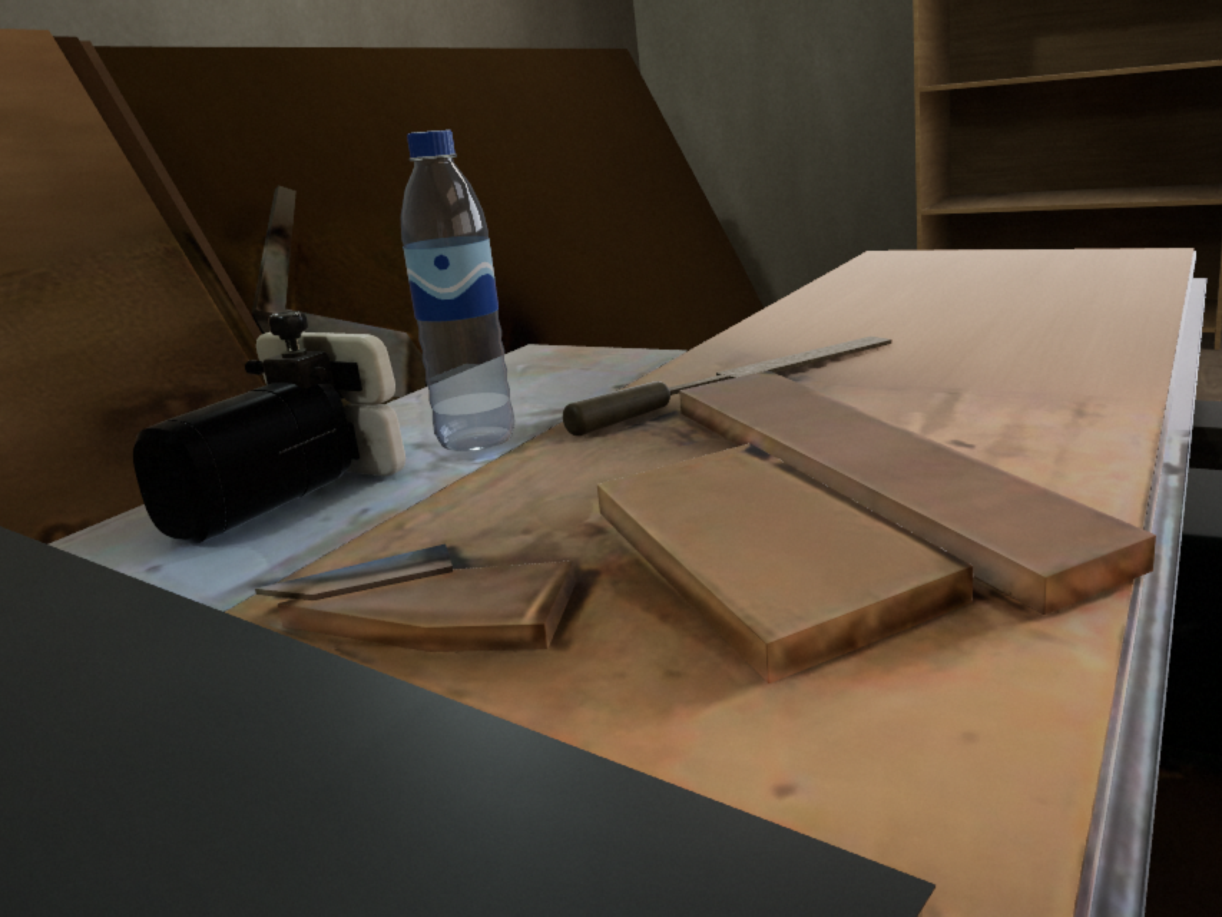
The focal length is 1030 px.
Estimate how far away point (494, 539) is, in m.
0.595
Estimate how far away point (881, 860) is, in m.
0.326
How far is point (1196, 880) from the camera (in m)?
1.337
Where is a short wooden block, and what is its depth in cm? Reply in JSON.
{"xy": [797, 553], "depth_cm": 49.9}
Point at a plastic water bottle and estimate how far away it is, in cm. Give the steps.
Position in the image: (453, 287)
Opposite edges: (433, 156), (475, 449)
Apparent span = √((475 − 433)² + (449 − 156)²) = 296 px
Real span ≈ 20.3 cm
Depth = focal length × real span / apparent span = 1030 × 20.3 / 296 = 70.6 cm
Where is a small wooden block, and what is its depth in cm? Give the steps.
Position in the image: (354, 596)
Opposite edges: (289, 598), (568, 598)
Apparent span = 568 − 289 = 279 px
Real span ≈ 13.9 cm
Depth = focal length × real span / apparent span = 1030 × 13.9 / 279 = 51.3 cm
